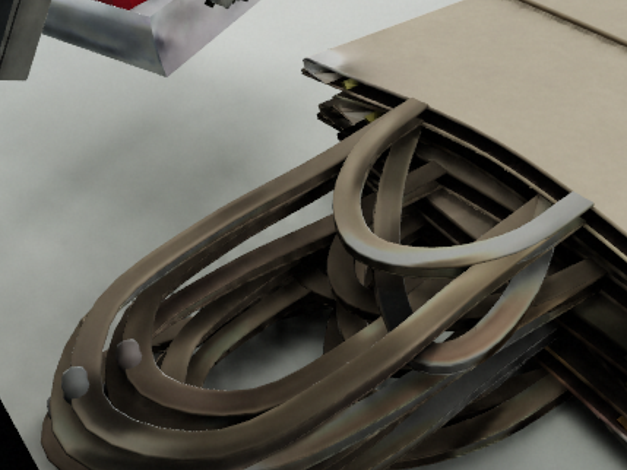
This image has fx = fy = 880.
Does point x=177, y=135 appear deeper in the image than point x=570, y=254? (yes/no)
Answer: yes
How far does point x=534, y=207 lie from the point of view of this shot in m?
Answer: 0.50 m
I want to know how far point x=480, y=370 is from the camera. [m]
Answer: 0.48 m
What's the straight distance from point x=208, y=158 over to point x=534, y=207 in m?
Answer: 0.34 m
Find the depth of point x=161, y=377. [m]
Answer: 0.45 m
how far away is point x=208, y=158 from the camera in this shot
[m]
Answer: 0.75 m
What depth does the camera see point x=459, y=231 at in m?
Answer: 0.56 m
